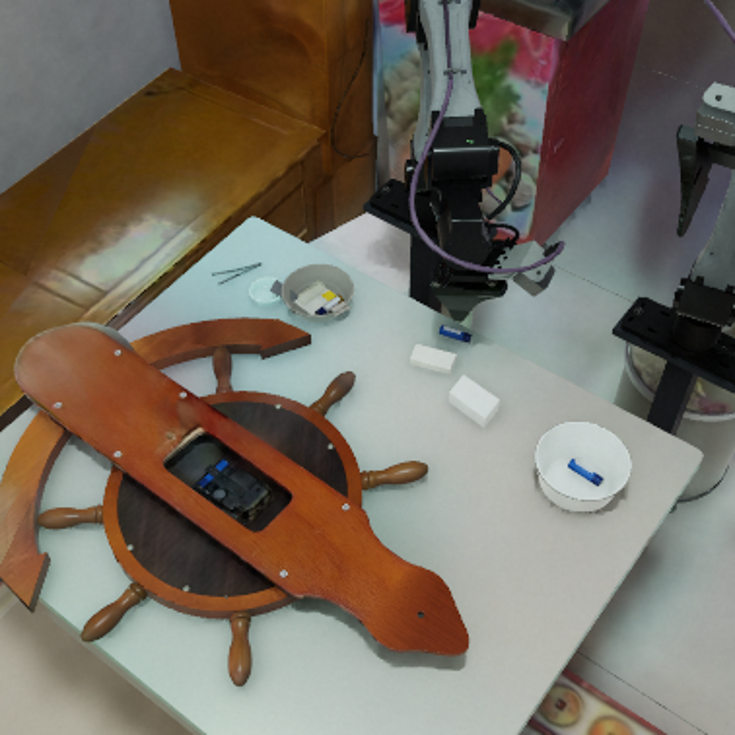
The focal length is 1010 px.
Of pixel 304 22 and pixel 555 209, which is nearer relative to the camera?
pixel 304 22

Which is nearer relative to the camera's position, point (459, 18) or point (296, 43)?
point (459, 18)

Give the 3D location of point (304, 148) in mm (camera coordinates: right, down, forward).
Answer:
(-129, -443, 2076)

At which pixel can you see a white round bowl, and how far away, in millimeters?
(578, 434), 1348 millimeters

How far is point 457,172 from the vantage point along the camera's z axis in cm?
123.5

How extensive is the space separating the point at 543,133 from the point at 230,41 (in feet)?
2.218

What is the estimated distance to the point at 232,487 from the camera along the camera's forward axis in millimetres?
1284

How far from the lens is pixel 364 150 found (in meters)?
2.270

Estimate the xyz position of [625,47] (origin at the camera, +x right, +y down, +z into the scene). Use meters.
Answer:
(0.532, -0.661, 2.162)

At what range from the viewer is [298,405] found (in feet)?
4.583

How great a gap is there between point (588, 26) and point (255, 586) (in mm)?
1272

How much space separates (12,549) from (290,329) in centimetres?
50.0

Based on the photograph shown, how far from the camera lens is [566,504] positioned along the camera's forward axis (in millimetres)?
1291

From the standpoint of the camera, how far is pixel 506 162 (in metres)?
2.132

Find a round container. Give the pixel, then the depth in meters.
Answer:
[345, 284], 1.558 meters

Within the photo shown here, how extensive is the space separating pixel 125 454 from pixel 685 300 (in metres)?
0.767

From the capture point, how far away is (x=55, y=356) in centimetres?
141.6

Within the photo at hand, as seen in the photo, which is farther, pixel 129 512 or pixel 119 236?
pixel 119 236

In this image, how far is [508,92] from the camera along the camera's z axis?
6.530 ft
